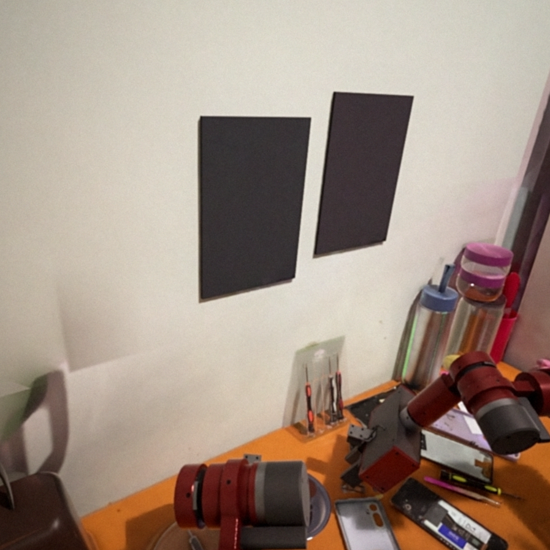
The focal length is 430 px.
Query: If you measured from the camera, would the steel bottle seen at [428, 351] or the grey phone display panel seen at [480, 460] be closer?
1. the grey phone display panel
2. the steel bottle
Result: 1
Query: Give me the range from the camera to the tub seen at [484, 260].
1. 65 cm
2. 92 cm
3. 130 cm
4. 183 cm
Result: 2
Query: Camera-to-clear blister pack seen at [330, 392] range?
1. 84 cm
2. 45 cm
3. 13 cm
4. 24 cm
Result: 1
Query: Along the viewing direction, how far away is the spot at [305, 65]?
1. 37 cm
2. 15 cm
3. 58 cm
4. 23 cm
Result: 3
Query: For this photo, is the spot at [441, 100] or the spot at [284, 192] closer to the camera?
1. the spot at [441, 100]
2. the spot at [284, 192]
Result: 2
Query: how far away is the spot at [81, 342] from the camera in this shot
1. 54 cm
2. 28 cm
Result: 1
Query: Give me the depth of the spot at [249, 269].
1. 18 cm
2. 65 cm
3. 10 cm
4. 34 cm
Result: 2
